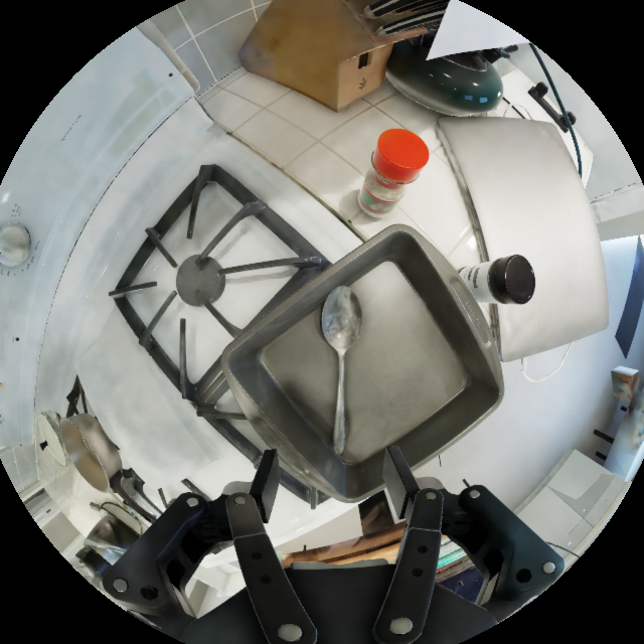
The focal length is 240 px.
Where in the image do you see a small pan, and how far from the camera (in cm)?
(104,455), 23.9 cm

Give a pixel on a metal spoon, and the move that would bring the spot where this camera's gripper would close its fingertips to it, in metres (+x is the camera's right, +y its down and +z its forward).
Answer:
(341,313), offset (0.014, -0.086, 0.118)

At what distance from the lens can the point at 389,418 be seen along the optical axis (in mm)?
250

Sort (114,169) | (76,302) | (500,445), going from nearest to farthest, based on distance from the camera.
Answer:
(114,169) < (76,302) < (500,445)

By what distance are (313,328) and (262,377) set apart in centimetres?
7.4

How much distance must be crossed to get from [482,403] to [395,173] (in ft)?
0.790

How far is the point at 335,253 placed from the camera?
273 mm

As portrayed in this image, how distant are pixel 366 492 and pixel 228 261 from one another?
334 millimetres

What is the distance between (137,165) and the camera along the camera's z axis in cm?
21.4

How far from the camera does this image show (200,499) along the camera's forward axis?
6.8 centimetres

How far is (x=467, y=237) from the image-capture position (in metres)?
0.260

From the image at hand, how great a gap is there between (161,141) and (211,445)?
443 millimetres

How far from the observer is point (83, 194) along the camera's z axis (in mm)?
140

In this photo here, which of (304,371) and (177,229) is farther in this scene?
(177,229)

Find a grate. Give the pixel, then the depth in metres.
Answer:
(315, 260), 0.256 metres

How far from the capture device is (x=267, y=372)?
0.250 m

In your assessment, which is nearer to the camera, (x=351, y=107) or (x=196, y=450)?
(x=351, y=107)

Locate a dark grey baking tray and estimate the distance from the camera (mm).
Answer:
(403,385), 247 mm

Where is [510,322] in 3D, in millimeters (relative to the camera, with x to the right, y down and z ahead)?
(244, 1, 245)

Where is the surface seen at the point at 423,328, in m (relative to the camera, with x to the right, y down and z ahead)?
(0.108, 0.007, 0.242)

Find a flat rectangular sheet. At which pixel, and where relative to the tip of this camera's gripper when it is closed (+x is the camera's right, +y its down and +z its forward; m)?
(115, 357), offset (-0.351, -0.018, 0.173)

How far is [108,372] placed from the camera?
0.958 ft
